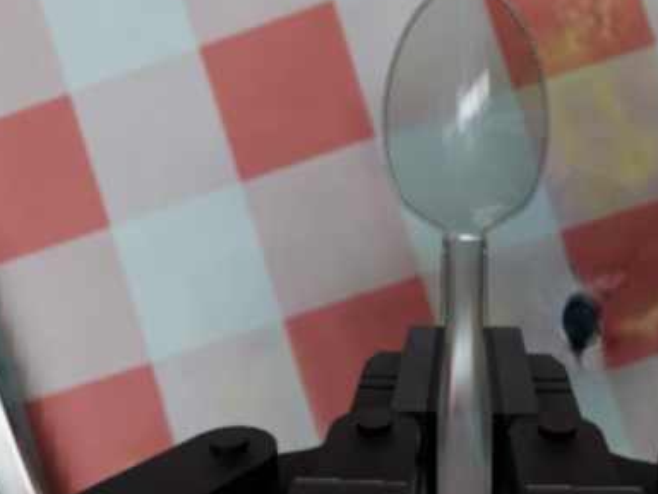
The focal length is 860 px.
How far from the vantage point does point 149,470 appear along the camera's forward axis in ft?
0.353

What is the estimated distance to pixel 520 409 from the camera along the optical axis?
0.395 feet

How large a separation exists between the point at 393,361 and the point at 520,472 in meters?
0.048

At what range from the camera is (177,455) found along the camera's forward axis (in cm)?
11.1

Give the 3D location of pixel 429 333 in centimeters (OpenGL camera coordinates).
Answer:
(1.8, -1.5, -14.9)

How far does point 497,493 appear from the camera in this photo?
0.403ft

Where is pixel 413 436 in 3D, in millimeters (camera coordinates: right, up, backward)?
(11, -24, -112)

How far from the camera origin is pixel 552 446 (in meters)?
0.108

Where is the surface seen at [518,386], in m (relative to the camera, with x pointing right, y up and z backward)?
(0.028, -0.021, -0.127)

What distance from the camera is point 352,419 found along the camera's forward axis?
0.386 ft

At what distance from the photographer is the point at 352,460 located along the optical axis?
10.7cm

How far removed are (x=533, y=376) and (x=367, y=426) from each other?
0.130 feet

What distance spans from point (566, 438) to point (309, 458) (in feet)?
0.113

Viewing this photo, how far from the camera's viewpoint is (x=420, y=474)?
114mm

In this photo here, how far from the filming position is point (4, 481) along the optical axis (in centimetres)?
24.1

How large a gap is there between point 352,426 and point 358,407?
16 millimetres
